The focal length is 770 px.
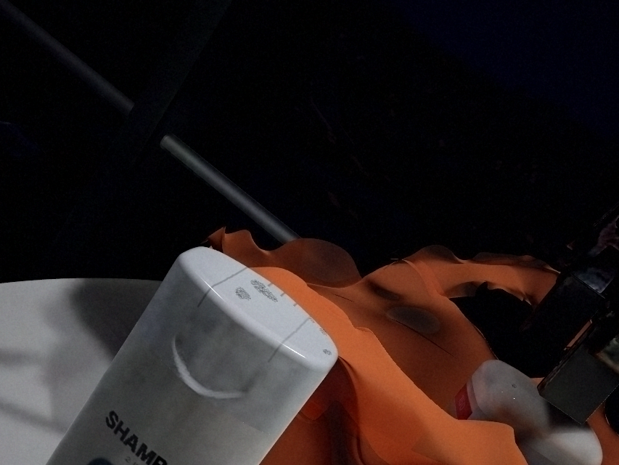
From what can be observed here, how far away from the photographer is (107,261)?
1451 millimetres

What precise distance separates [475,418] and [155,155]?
1099 millimetres

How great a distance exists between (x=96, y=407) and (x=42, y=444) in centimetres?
10.1

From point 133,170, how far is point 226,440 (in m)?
1.181

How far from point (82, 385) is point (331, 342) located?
167 mm

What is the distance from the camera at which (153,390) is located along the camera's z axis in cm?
18.5

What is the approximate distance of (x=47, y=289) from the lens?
36.7 cm

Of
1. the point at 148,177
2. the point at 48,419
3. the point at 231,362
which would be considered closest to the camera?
the point at 231,362

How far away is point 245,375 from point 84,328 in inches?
7.89

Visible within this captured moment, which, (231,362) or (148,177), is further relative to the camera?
(148,177)

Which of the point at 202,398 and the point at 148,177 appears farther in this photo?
the point at 148,177

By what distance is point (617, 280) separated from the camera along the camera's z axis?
0.290 metres

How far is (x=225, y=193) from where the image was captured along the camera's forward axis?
1284 mm

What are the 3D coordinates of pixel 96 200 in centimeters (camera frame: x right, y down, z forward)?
(-37.1, -5.6, 133.9)

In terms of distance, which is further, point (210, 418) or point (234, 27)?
point (234, 27)

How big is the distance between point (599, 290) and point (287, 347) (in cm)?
22.3

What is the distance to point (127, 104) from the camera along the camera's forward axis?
135.7 centimetres

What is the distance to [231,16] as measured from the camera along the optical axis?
1.256 meters

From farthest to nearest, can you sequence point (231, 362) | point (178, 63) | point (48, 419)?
point (178, 63)
point (48, 419)
point (231, 362)

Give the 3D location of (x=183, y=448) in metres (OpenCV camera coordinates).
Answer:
(-0.030, 0.052, 0.185)

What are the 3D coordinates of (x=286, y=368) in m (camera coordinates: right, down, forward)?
(-0.005, 0.031, 0.177)

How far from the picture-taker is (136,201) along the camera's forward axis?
139.5 centimetres

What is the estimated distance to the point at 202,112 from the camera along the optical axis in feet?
4.520
